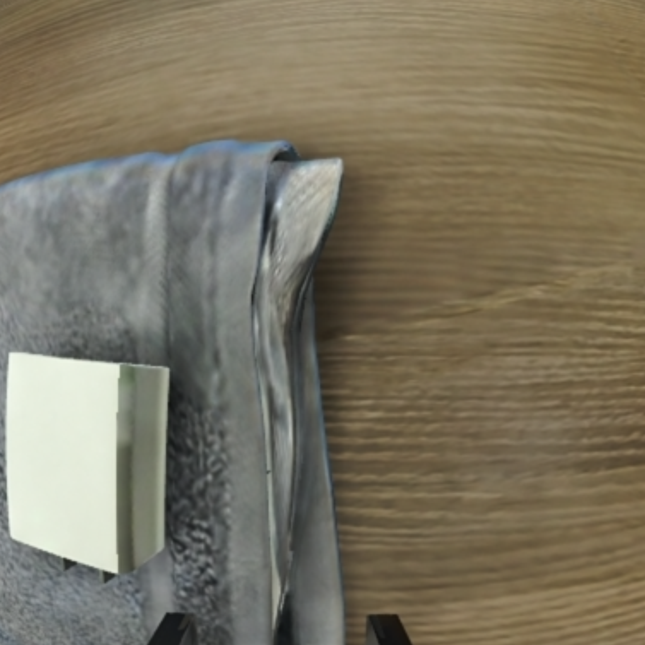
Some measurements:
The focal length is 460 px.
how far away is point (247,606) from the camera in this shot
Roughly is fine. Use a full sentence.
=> Along the camera's viewing axis, point (247,606) is 4 inches out.
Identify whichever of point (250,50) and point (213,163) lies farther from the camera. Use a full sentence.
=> Of point (250,50) and point (213,163), the more distant from the viewpoint is point (250,50).
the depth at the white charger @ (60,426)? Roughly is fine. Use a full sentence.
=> Looking through the camera, the white charger @ (60,426) is about 3 inches away.
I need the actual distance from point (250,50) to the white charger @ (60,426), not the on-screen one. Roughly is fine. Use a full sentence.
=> The actual distance between point (250,50) and the white charger @ (60,426) is close to 5 inches.
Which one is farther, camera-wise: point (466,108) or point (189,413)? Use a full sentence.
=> Seen from the camera, of point (466,108) and point (189,413) the further one is point (466,108).
